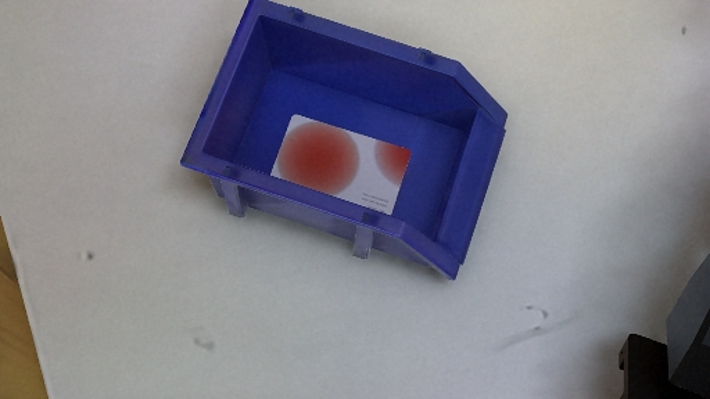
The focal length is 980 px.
Q: Measure the straight-line distance from the blue plastic box seen at x=449, y=176 to pixel x=168, y=340.
1: 17.8 in
2: 8.4 in
3: 79.9 in
4: 37.7 in
A: 2: 8.4 in
Q: So how far away from us is the blue plastic box seen at x=449, y=176 in this picture?
1: 8.3 in
2: 26.0 in
3: 14.7 in
A: 2: 26.0 in
Q: How far away from the viewer does pixel x=698, y=227 sit?
1: 16.6 in
2: 41.8 in
3: 26.3 in
A: 3: 26.3 in
Q: How far does the camera sit from pixel x=47, y=78?
1: 26.9 in
2: 50.4 in
3: 177.0 in
4: 94.5 in
A: 1: 26.9 in
